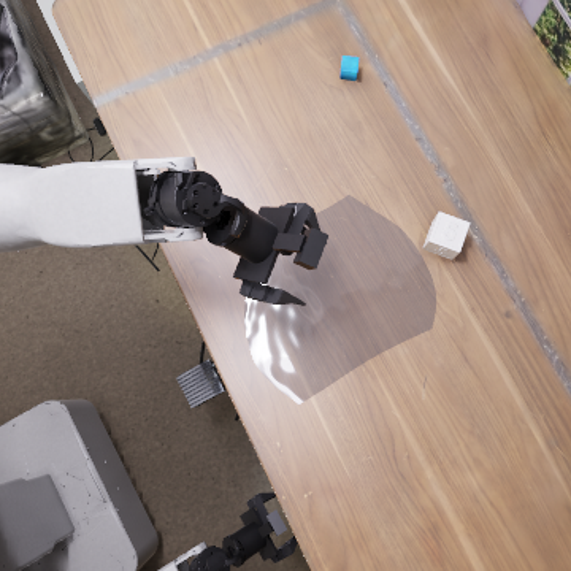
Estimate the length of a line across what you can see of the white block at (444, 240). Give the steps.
Actual size ≈ 6.6 cm
Edge pixels: (439, 255), (453, 216)
Size in pixels = sqrt((453 - 439)^2 + (255 - 216)^2) = 41 px
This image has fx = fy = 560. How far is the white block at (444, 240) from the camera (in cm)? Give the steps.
Depth = focal length * actual size / size in pixels = 560 * 6.6 / 41 = 90.1 cm
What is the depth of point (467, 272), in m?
0.893
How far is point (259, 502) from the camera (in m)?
1.153
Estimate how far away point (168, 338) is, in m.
1.736
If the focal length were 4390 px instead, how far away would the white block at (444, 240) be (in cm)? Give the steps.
Depth = focal length * actual size / size in pixels = 4390 * 6.6 / 41 = 706.7 cm
